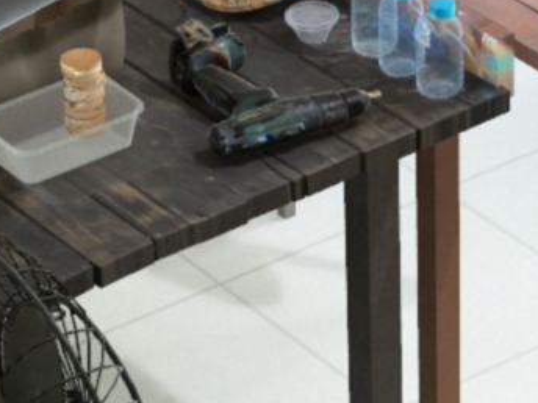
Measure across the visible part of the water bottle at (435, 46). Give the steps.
Real size ≈ 5.4 cm
Edges: (416, 46), (462, 46)
Size in pixels = 462 - 416 = 46 px
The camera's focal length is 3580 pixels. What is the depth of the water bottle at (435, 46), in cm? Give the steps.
Depth = focal length * real size / size in pixels = 3580 * 5.4 / 46 = 420.3 cm
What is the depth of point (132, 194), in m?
4.08
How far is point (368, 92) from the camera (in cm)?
418.2
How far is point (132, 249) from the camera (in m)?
3.98
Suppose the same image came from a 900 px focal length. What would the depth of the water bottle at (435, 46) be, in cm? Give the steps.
Depth = focal length * real size / size in pixels = 900 * 5.4 / 46 = 105.7 cm
